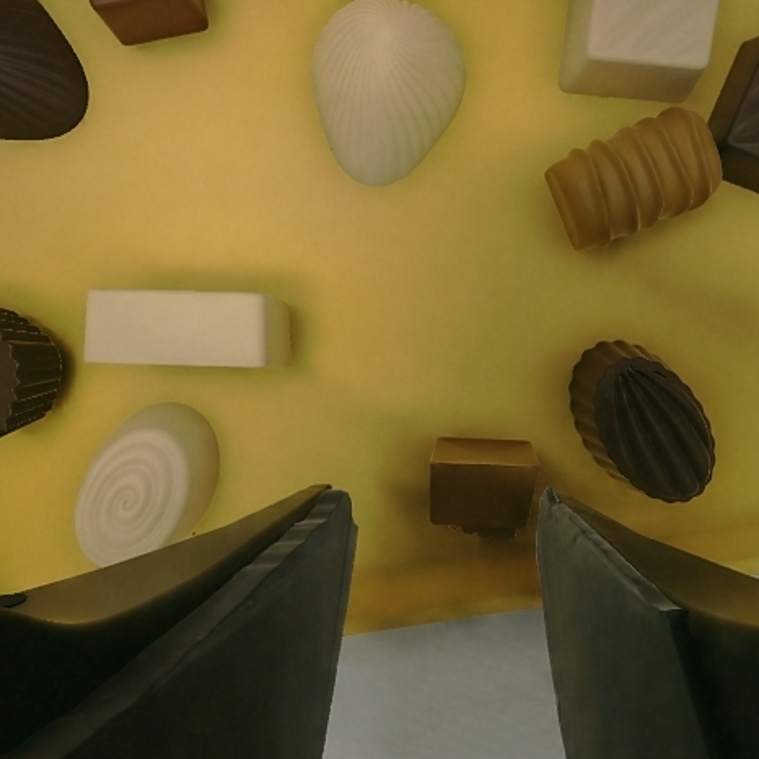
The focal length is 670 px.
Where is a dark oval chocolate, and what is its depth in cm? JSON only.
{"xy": [606, 383], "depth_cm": 13.3}
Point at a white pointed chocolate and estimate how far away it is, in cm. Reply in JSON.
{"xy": [378, 101], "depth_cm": 13.0}
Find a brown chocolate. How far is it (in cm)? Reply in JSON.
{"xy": [499, 497], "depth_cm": 12.9}
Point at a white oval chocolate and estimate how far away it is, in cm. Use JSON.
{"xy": [158, 507], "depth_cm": 14.1}
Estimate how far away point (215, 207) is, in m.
0.14
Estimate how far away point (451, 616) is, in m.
0.14
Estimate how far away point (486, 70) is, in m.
0.14
